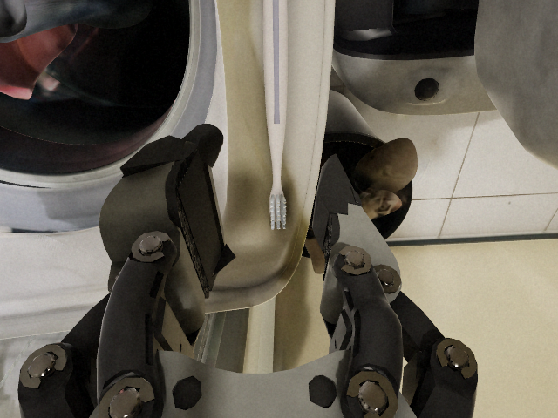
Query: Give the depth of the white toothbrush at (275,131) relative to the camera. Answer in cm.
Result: ~21.1 cm
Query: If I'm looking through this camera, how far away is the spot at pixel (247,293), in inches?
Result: ~12.2 in
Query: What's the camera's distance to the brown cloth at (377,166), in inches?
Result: ~27.0 in
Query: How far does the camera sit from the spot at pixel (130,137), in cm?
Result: ~40.5 cm
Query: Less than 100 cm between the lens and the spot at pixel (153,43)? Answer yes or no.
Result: yes
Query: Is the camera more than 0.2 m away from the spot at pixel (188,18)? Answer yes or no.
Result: yes
